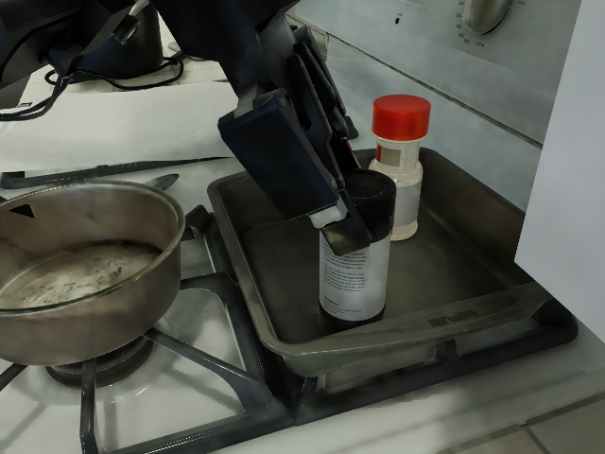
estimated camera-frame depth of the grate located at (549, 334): 13.9 in
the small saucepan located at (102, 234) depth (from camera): 16.6 in
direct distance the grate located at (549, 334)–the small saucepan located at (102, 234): 14.3 in
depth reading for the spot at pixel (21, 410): 13.9 in
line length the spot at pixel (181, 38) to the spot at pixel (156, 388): 10.2 in
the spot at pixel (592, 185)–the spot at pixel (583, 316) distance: 1.1 in
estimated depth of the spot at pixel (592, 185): 3.6 in
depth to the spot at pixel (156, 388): 14.4 in
